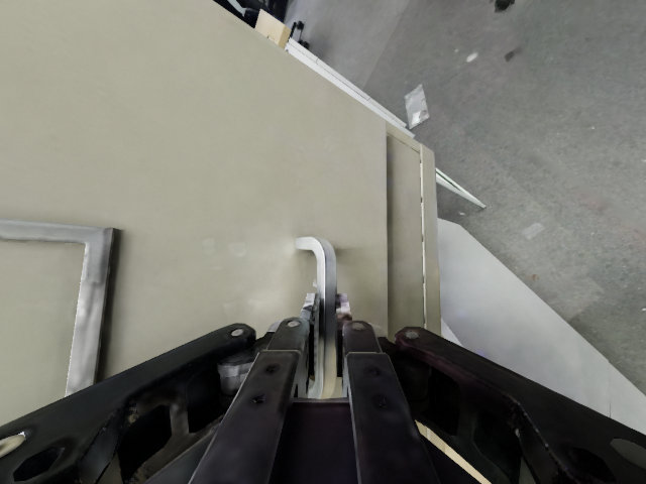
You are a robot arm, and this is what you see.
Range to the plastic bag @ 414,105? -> 1349 millimetres
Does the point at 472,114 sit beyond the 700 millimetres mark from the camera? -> Yep
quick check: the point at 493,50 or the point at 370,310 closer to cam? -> The point at 370,310
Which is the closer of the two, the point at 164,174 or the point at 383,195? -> The point at 164,174
